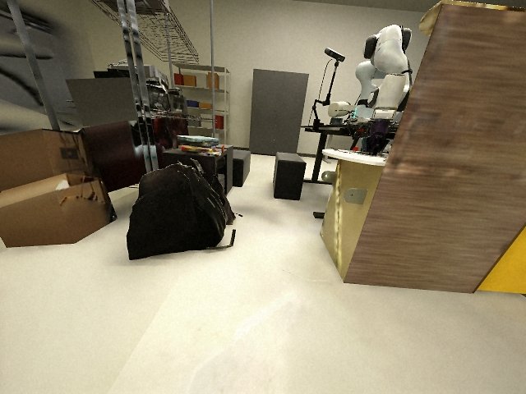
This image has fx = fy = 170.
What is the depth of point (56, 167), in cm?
82.0
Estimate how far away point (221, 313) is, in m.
0.625
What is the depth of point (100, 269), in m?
0.752
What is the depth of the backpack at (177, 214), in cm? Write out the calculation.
Actual size ~ 45.6 cm
Endpoints: (171, 164), (182, 251)
Apparent size = sqrt((182 - 171)**2 + (251 - 164)**2) = 88 px
Distance from the camera = focal length * actual size / apparent size = 170 * 45.6 / 88 = 88.1 cm
